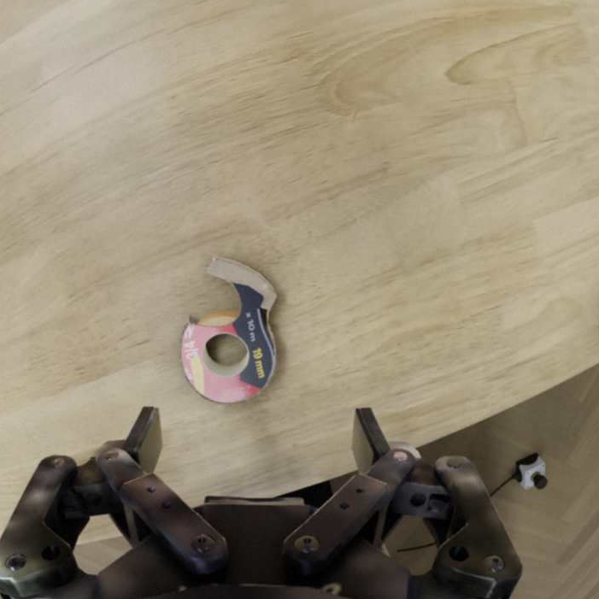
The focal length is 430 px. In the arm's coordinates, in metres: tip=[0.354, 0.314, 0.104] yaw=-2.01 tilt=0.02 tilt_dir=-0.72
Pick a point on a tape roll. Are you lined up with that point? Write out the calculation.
Tape roll: pixel (243, 387)
Spot straight below the gripper: (256, 360)
Error right in the picture: about -0.009 m
Error up in the picture: about -0.019 m
Picture right, in the arm's axes = (cos(yaw), sin(yaw)) = (cos(-2.01), sin(-2.01)) = (-0.425, -0.905)
Picture up, in the arm's axes = (-sin(yaw), cos(yaw)) = (0.905, -0.425)
Move = error right * picture right + error up * picture up = -0.009 * (-0.425, -0.905) + (-0.019) * (0.905, -0.425) = (-0.013, 0.016) m
Target = tip + move = (0.354, 0.314) + (-0.013, 0.016) = (0.341, 0.330) m
Distance to move = sqrt((-0.013)^2 + 0.016^2) = 0.021 m
Lined up (within 0.02 m)? 0.021 >= 0.02, so no
